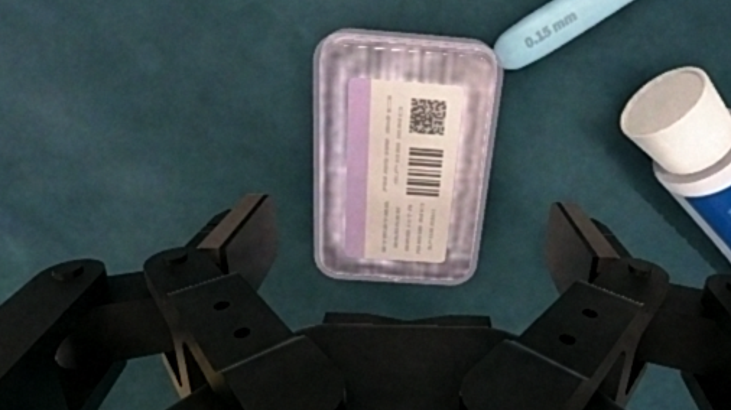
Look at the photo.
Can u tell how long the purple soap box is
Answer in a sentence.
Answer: In the real world, the longest dimension of the purple soap box is about 94 mm.
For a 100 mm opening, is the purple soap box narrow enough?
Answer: Yes.
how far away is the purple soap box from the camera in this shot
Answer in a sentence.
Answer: The estimated depth of the purple soap box from the camera is 167 mm.
